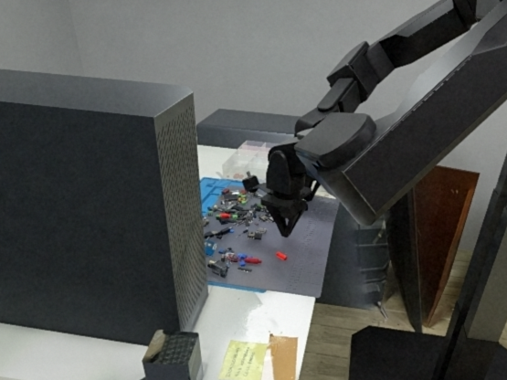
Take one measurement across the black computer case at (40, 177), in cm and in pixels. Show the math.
Real size ≈ 38.0 cm
Endpoints: (33, 72), (52, 331)
Apparent size = √((52 − 33)² + (331 − 72)²) = 260 px
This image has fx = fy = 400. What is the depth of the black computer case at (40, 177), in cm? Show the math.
Depth = focal length × real size / apparent size = 400 × 38.0 / 260 = 58.5 cm
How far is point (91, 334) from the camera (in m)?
0.613
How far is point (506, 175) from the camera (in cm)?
87.4
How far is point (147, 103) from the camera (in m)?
0.483
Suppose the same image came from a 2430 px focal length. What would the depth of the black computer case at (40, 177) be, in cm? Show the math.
Depth = focal length × real size / apparent size = 2430 × 38.0 / 260 = 355.2 cm
